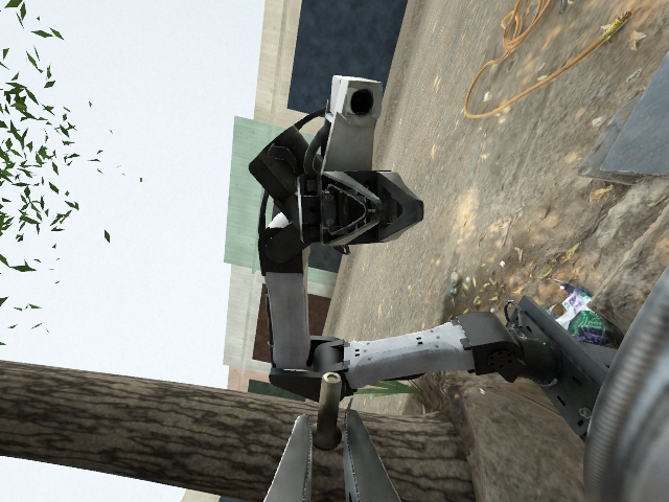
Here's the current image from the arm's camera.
How far is pixel [69, 435] away from the small metal fastener seen at [327, 430]?
(A) 299 millimeters
(B) 534 millimeters
(C) 954 millimeters
(D) 1705 millimeters
(C)
How far from the camera would you say the small metal fastener seen at [327, 430] is?
(A) 50 millimeters
(B) 81 millimeters
(C) 30 millimeters
(D) 19 millimeters
(B)
At what distance from the camera does pixel [399, 341] appear?
(A) 2554 millimeters
(B) 1424 millimeters
(C) 443 millimeters
(D) 794 millimeters
(C)
Of pixel [69, 435] and pixel [659, 281], which lies nearer to the camera?
(A) pixel [659, 281]
(B) pixel [69, 435]
(A)
Report the point-to-point distance between pixel [484, 346] and pixel [399, 341].
(A) 56 millimeters
(B) 121 millimeters
(C) 262 millimeters
(D) 26 millimeters
(B)
